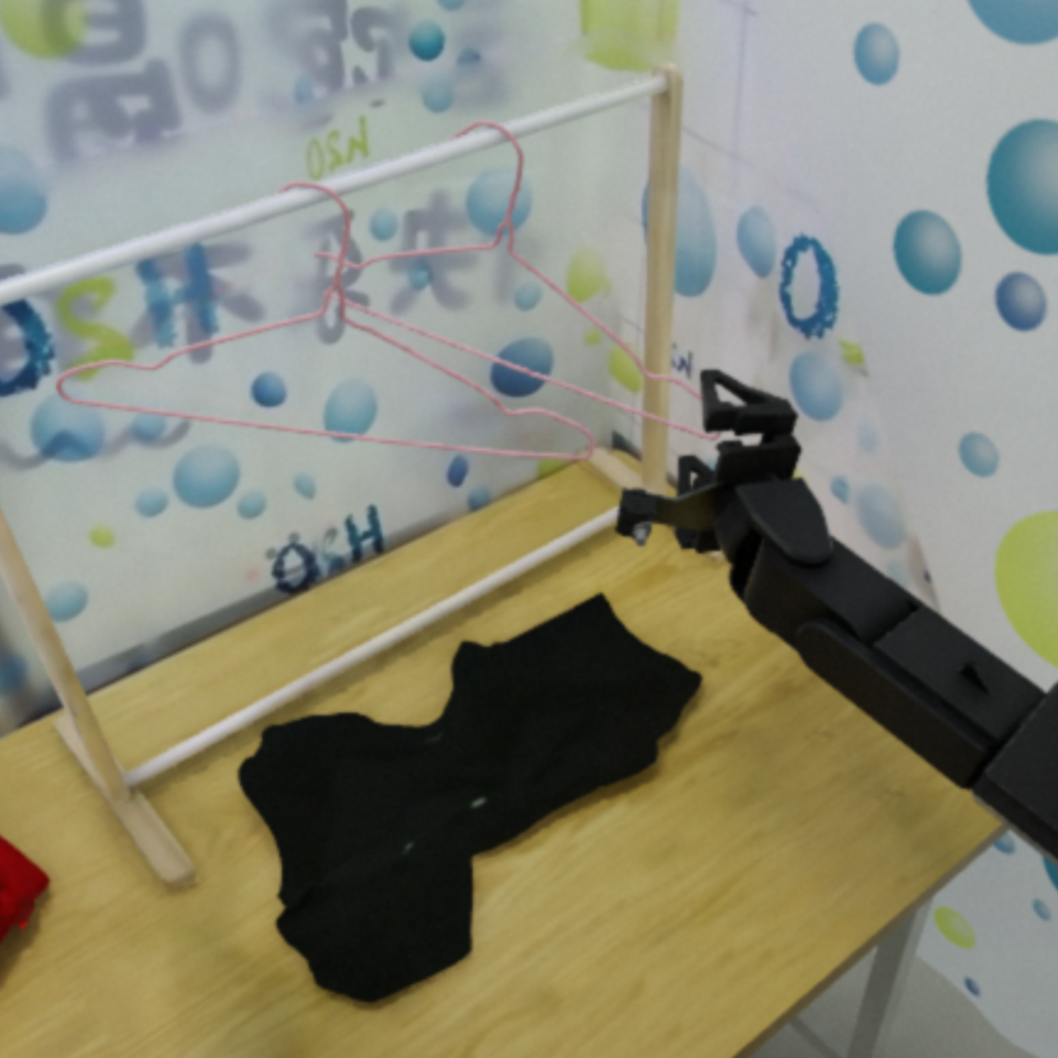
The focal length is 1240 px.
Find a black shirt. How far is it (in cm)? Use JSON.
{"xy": [576, 686], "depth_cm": 108.6}
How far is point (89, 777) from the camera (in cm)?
100.2
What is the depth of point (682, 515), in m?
0.91
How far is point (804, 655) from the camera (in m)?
0.84
